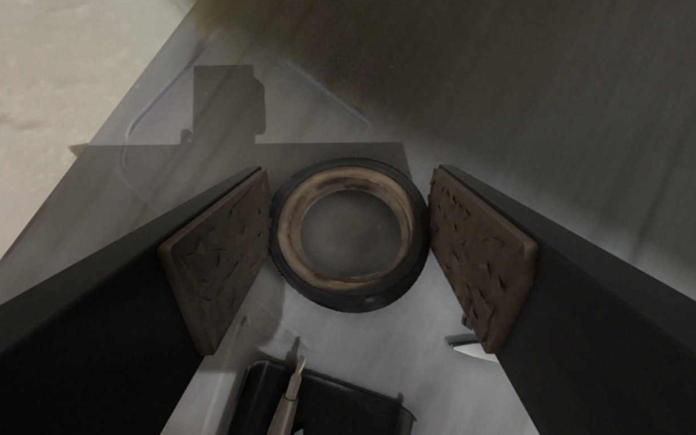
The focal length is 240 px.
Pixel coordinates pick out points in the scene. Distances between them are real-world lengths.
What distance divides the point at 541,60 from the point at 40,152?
1.009 feet

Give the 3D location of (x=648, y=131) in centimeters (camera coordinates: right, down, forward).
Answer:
(14.3, -4.1, 11.2)

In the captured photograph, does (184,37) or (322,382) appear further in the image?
(184,37)

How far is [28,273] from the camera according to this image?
0.362 ft

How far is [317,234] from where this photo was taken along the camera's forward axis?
0.109 metres

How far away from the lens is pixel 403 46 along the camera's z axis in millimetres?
123

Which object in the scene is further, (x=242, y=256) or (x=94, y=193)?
(x=94, y=193)

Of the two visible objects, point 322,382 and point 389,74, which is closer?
point 322,382

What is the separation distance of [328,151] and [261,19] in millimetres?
81

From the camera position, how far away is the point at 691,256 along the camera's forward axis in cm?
10.3

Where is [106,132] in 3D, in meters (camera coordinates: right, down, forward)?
(-0.117, -0.041, 0.120)

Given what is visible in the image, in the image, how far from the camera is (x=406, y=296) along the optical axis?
0.104 metres

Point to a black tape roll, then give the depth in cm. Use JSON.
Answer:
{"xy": [306, 179], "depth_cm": 7.9}

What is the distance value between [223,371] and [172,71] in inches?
5.67

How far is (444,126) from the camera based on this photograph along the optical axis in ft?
0.379

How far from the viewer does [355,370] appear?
0.329 feet

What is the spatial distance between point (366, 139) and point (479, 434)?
13.2cm

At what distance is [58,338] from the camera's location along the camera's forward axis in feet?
0.080
